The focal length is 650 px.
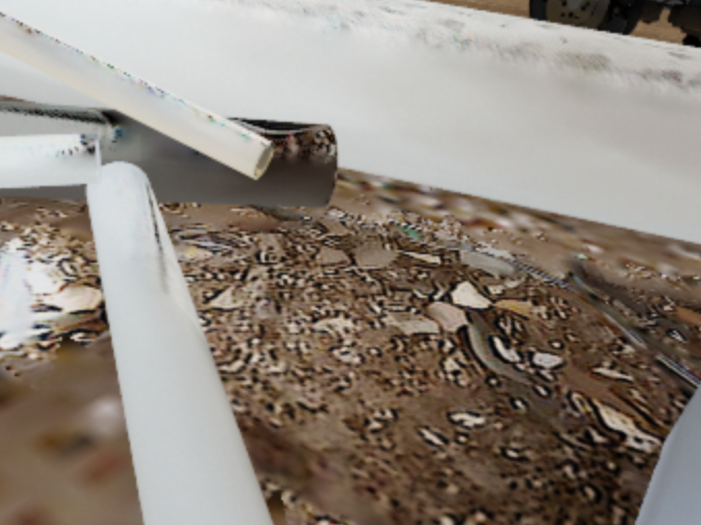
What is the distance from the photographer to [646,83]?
0.37 m

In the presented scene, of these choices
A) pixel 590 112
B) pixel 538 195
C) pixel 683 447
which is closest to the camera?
pixel 683 447

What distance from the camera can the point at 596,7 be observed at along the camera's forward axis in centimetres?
95.0

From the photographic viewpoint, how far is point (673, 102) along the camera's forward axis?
0.37m

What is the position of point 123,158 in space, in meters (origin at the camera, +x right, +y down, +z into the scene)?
(-0.114, -0.052, 0.310)

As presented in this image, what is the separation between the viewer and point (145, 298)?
21.8 centimetres

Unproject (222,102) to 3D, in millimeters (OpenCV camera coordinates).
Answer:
(-80, -99, 388)

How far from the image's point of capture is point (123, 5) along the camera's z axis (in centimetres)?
37.4

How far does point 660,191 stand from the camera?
1.257 ft

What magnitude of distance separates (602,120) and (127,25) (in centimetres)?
28.1

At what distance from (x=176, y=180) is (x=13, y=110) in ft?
0.28

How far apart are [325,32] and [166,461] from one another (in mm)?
280

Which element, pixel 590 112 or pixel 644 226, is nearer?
pixel 590 112

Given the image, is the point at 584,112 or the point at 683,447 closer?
the point at 683,447

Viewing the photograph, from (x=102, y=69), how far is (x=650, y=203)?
311mm

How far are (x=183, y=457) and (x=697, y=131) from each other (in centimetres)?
32.8

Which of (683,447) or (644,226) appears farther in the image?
(644,226)

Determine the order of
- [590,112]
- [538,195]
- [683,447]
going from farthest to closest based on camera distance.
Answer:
[538,195], [590,112], [683,447]

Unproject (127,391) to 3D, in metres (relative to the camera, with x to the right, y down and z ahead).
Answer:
(-0.068, 0.039, 0.193)

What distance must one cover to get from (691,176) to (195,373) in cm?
30.6

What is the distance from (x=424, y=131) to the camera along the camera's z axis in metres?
0.38

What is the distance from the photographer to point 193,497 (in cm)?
15.7

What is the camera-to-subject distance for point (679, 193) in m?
0.38
